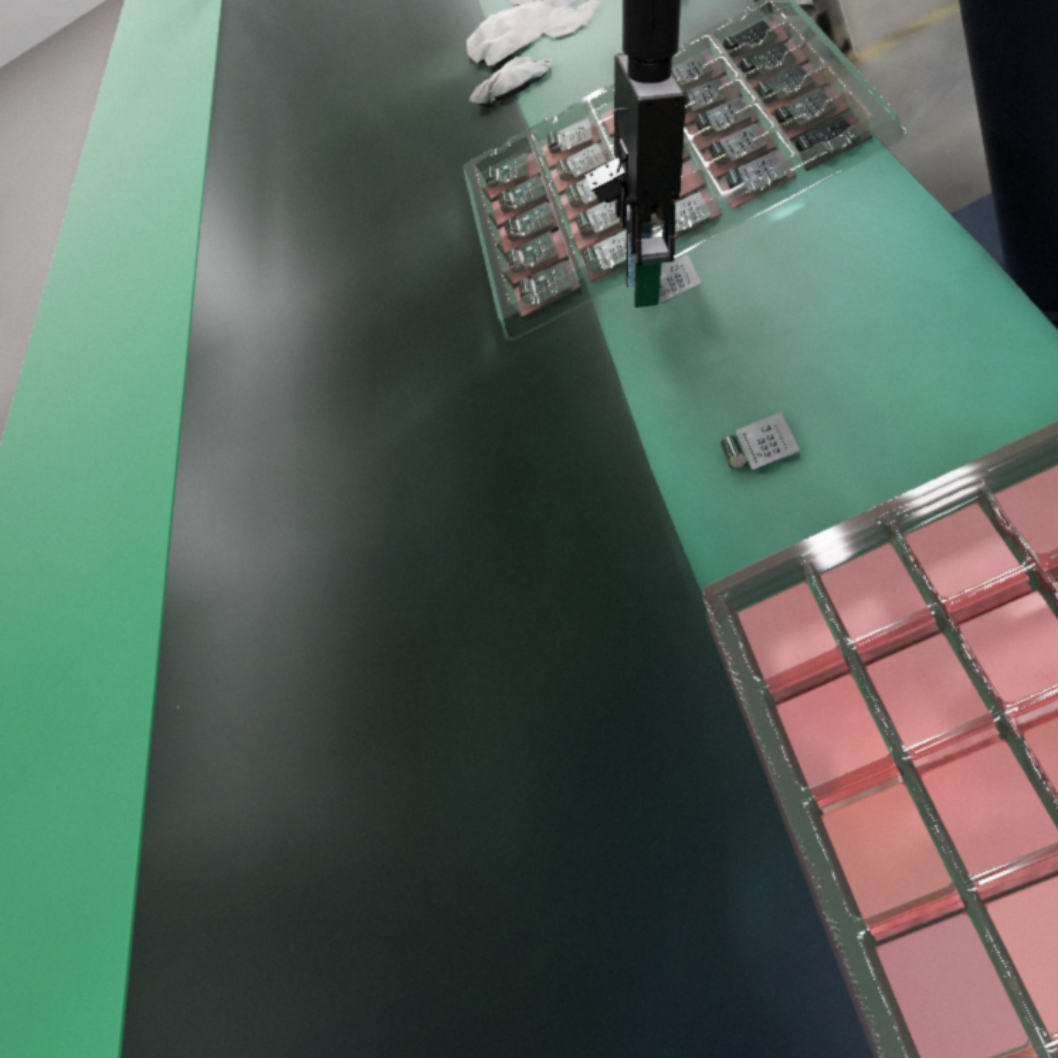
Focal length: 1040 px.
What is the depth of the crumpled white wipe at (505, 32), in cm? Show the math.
Physical span: about 14.1 cm
Edge pixels: (471, 58), (544, 5)
Span in the image = sqrt((544 - 471)^2 + (58 - 5)^2) = 90 px
Distance = focal length * physical span / span in the image = 1040 * 14.1 / 90 = 162.9 cm
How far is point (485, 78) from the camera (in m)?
1.57
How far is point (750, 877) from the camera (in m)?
0.68
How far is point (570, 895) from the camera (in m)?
0.73
